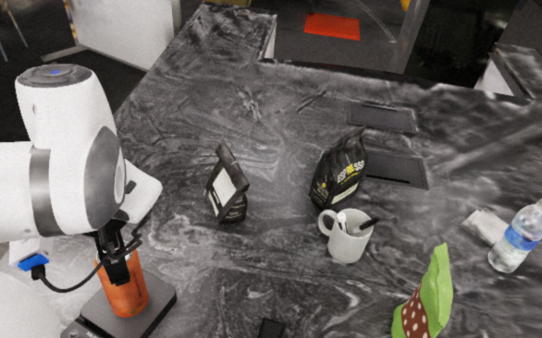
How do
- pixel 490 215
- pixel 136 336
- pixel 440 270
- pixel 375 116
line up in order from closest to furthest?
pixel 440 270 → pixel 136 336 → pixel 490 215 → pixel 375 116

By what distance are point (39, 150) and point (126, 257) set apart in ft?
1.008

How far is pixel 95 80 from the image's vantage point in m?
0.406

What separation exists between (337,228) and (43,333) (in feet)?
2.217

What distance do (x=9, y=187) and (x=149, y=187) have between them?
0.176 metres

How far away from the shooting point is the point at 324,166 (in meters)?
0.882

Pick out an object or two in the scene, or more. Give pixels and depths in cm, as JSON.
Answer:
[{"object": "black packet", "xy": [229, 178], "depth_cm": 87.8}, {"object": "white mug", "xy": [352, 249], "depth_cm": 81.9}, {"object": "green snack bag", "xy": [416, 317], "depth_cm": 67.5}, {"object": "water bottle", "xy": [530, 215], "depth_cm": 77.2}]

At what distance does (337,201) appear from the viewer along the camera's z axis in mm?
949

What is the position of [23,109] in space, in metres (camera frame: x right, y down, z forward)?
(-0.246, -0.059, 0.386)

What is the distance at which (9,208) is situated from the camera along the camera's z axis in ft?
1.096

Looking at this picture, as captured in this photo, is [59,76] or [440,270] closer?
[59,76]

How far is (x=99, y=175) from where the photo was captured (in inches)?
14.18

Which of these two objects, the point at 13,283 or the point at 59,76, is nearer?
the point at 13,283

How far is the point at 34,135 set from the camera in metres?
0.404

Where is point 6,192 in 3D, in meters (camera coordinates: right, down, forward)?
(-0.226, 0.020, 0.332)

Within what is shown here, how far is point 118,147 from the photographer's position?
1.319ft

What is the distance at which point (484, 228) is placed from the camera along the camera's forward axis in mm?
934

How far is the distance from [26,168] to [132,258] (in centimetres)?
31.4
